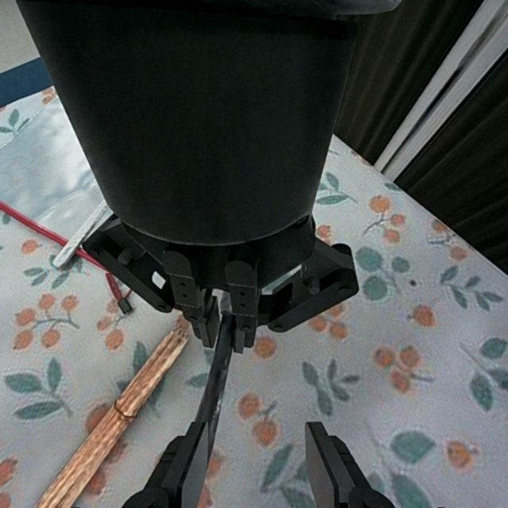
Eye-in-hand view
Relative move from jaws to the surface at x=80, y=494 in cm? 16.5 cm left, 12.5 cm down and 13.9 cm forward
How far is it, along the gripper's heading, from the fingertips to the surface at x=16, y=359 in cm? 16.7 cm
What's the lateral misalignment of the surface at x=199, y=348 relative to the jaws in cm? 6.3 cm left
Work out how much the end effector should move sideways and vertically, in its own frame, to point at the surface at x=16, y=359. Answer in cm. 26.8 cm left and 1.3 cm down
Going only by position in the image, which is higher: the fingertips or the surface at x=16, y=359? the surface at x=16, y=359
